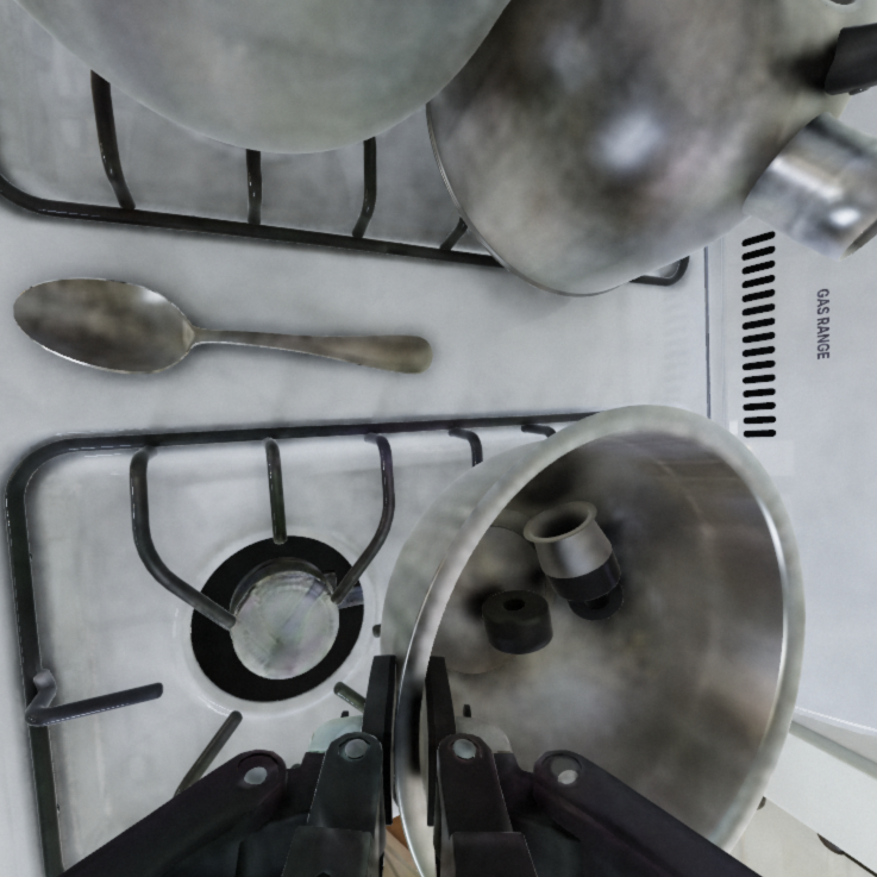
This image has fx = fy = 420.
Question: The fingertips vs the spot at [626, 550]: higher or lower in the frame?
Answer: The fingertips are lower in the frame.

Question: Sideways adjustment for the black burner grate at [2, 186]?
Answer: Best guess: 0.176 meters to the left.

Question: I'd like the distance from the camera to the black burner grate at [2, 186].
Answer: Approximately 0.181 meters.

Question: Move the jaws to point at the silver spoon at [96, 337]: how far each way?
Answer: Translate 0.142 meters to the left and 0.124 meters up.

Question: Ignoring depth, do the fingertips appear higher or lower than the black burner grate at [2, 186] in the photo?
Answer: The fingertips are lower in the photo.

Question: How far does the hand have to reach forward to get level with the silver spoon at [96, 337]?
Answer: Approx. 0.065 meters.

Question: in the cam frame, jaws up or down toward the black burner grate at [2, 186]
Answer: Nudge it up.

